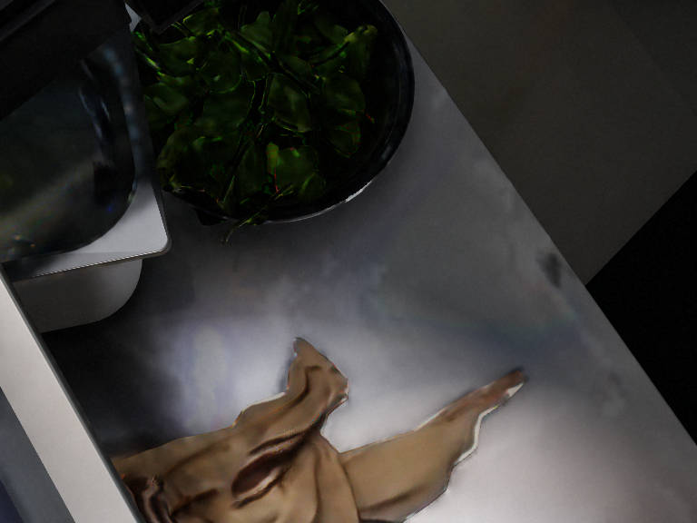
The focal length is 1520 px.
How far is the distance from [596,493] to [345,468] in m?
0.145

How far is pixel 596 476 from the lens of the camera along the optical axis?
876mm

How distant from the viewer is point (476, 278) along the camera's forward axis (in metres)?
0.921

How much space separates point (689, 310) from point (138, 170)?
84.3 centimetres

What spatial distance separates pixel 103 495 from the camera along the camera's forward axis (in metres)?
0.462

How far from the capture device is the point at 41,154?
2.668 feet

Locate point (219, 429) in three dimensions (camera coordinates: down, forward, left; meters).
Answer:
(0.098, 0.885, 0.075)

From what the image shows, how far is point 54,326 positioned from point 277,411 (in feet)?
0.468

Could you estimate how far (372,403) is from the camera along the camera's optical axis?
892 mm

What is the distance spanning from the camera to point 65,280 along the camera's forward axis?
0.813m

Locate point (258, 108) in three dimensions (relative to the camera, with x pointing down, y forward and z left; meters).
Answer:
(-0.093, 0.922, 0.055)

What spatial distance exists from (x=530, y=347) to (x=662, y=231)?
658 mm

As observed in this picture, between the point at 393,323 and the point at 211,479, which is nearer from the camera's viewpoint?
the point at 211,479

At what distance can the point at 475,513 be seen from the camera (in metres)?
0.868

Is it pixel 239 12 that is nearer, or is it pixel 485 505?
pixel 485 505

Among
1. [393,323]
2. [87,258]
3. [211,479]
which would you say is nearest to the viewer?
[87,258]

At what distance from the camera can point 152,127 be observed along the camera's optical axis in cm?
89.6
